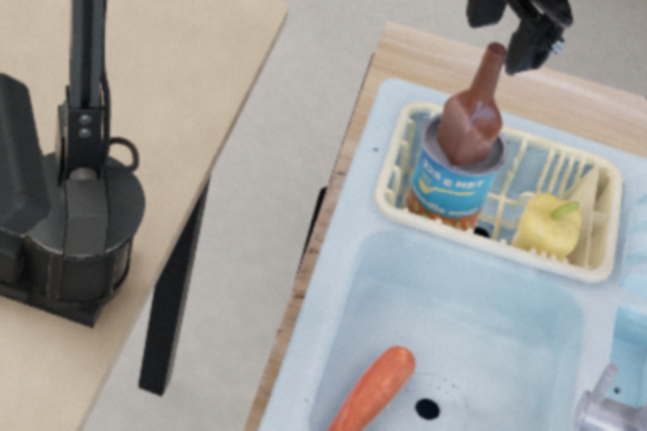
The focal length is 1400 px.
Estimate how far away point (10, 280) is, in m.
1.079
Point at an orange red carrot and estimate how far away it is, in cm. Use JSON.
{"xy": [378, 393], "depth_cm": 98.6}
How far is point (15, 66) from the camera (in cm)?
127.4
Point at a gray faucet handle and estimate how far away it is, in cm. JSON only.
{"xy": [580, 412], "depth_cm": 90.6}
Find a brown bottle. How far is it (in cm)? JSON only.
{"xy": [467, 108], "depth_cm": 102.1}
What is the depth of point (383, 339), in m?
1.050
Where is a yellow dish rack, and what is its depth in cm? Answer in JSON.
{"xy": [592, 202], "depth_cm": 108.2}
